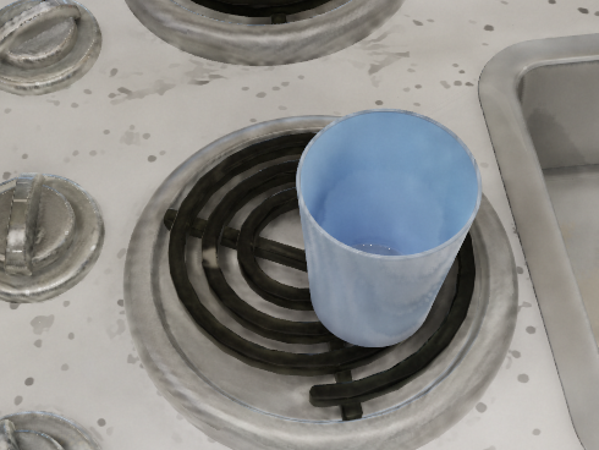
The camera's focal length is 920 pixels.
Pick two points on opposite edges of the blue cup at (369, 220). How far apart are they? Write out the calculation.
Real size ≈ 4.7 cm
Endpoints: (295, 184), (453, 261)
Size in pixels = √((453 − 295)² + (261 − 184)²) = 176 px
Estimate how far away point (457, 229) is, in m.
0.260
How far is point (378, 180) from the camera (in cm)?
28.0
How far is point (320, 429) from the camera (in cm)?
28.4
